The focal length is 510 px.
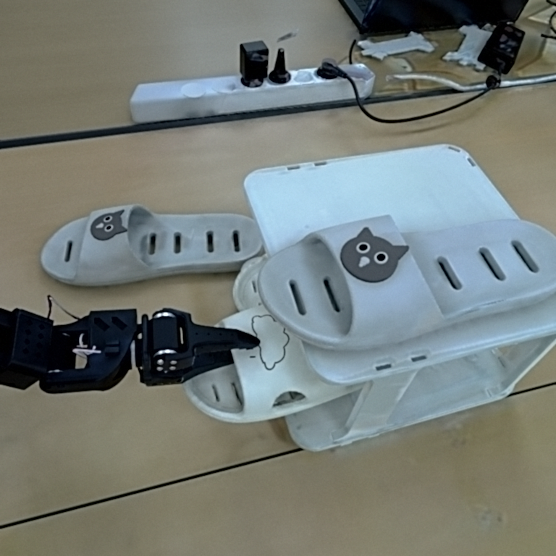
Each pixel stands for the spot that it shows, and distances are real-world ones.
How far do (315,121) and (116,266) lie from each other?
16.88 inches

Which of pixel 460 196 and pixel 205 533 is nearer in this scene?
pixel 205 533

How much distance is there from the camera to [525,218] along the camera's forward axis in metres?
0.74

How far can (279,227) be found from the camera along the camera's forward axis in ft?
1.56

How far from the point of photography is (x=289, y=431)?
512 millimetres

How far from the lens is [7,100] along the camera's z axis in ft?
2.69

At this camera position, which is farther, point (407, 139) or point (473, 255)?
point (407, 139)

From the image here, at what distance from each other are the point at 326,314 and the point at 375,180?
0.19 metres

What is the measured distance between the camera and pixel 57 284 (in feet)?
2.04

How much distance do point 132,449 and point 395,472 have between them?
0.26m

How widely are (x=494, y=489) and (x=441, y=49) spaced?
82.7 centimetres

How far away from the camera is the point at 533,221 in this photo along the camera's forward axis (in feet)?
2.42

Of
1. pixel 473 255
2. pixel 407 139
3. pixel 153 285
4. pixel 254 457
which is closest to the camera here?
pixel 473 255

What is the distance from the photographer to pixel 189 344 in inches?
16.07

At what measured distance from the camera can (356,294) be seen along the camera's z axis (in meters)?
0.38

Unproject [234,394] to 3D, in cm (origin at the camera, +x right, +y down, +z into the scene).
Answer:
(-3.9, 10.5, 46.1)

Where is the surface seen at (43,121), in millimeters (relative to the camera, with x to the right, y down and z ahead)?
(-364, -244, 796)
